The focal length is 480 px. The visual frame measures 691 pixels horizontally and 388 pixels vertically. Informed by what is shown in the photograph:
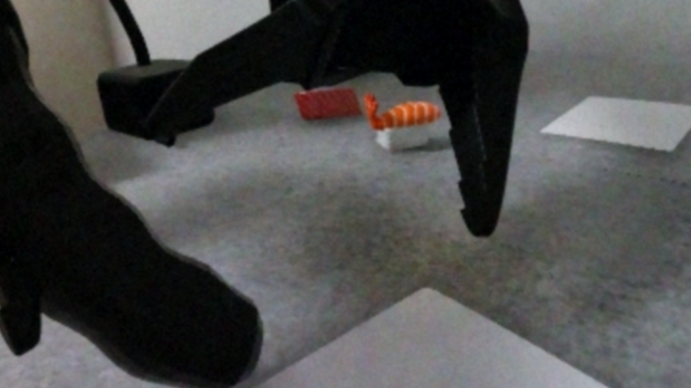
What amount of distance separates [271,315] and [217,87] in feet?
0.248

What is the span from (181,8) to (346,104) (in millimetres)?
684

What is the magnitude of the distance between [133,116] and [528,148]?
0.253 m

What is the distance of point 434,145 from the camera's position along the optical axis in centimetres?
29.3

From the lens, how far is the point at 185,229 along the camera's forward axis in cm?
20.9

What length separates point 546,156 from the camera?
271 millimetres

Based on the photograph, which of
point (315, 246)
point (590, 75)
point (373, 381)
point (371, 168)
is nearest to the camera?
point (373, 381)

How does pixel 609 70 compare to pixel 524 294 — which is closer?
pixel 524 294

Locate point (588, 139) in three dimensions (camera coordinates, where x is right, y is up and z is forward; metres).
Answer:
(0.133, 0.032, 0.292)

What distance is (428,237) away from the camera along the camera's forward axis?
200 mm

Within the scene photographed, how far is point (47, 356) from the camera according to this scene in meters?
0.140

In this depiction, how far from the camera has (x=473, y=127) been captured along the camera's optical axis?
0.497 ft

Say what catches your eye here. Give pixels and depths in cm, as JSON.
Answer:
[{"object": "orange shrimp sushi", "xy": [409, 121], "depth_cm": 27.7}, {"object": "red tuna sushi", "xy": [342, 104], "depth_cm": 34.1}, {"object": "white card", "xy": [651, 118], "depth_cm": 31.1}]

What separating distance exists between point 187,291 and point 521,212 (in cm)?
15.9

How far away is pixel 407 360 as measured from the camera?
5.43 inches

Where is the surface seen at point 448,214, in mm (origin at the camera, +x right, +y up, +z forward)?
(42, -8, 217)

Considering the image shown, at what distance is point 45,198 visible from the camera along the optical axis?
0.286ft

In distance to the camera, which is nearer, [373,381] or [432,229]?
[373,381]
